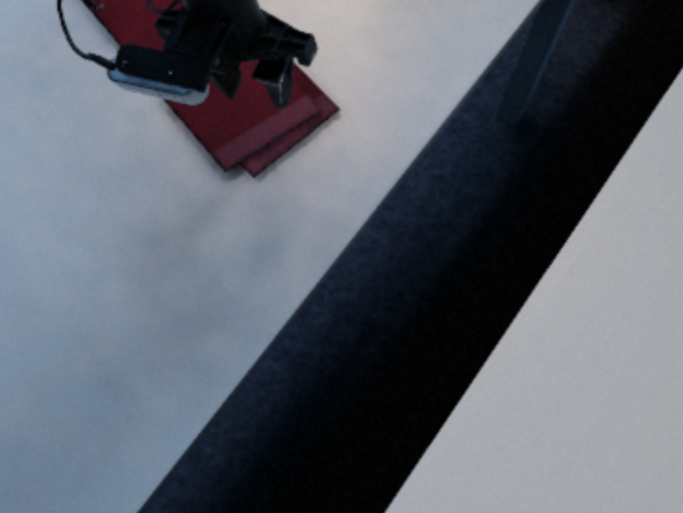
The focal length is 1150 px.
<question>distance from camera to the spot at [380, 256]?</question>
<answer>1915 mm</answer>
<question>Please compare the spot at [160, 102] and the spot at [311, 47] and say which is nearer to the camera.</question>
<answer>the spot at [311, 47]</answer>
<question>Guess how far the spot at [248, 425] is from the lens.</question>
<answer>1762 mm</answer>
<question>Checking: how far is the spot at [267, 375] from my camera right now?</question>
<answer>1801 mm</answer>
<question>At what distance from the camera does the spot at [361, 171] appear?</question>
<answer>1108 mm</answer>
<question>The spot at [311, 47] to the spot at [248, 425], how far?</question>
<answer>930 mm</answer>
